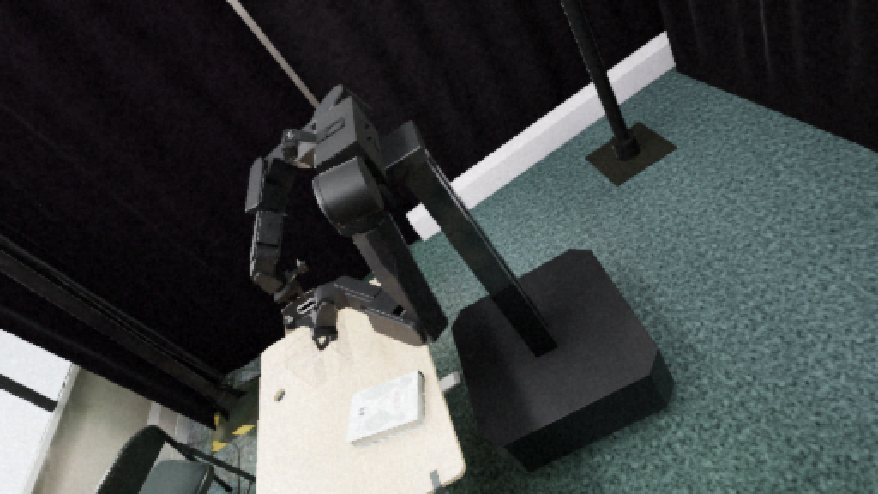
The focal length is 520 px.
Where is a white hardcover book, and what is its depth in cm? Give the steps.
Location: (372, 403)
Opposite edges: (348, 422), (425, 397)
Apparent span = √((425 - 348)² + (422 - 397)²) = 81 px
Actual span ≈ 22.1 cm
Distance = focal length · actual span / apparent span = 520 · 22.1 / 81 = 141.9 cm
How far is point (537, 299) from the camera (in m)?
1.891
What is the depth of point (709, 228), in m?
2.013
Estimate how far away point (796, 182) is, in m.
1.948
